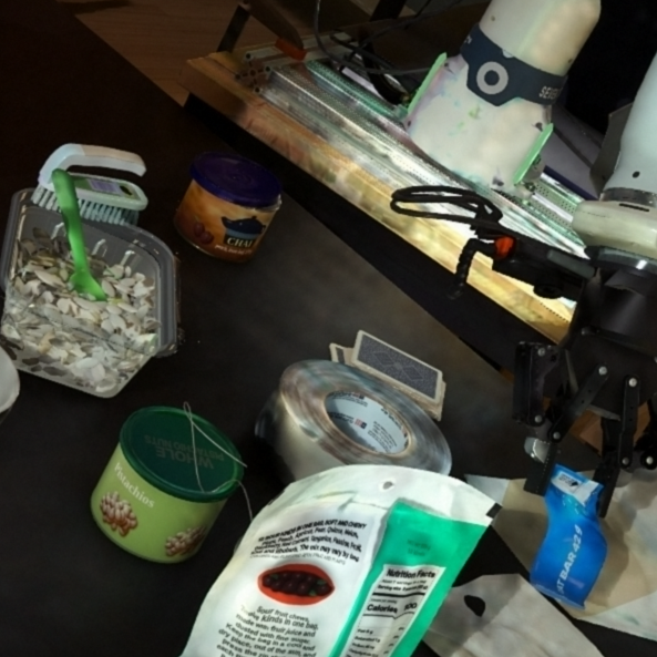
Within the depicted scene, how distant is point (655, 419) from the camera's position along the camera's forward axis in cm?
108.3

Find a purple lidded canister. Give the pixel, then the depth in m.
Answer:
[233,182], 1.371 m

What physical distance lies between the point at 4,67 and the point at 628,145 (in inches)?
28.70

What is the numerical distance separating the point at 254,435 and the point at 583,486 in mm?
265

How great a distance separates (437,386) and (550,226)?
14.59 inches

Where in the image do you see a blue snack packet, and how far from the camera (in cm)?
[579, 554], 104.0 cm

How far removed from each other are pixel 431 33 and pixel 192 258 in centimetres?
88.2

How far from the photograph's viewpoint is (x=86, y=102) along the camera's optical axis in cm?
153.6

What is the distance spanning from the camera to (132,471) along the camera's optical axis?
955 mm

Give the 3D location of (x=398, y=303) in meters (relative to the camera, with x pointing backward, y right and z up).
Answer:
(-1.490, 0.071, 0.026)

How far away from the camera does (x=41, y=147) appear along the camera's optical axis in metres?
1.40

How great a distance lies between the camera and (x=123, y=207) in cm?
132.8

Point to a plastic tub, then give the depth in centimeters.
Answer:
[40,204], 117.8 centimeters

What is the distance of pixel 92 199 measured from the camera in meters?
1.31

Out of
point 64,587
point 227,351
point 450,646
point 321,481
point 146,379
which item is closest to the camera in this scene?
point 321,481

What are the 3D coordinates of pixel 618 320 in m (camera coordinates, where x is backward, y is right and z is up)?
(-1.032, 0.205, 0.005)

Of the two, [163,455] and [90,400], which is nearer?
[163,455]

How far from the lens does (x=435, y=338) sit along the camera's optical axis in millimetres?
1463

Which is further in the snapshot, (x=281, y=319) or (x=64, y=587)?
(x=281, y=319)

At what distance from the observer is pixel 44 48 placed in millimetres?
1603
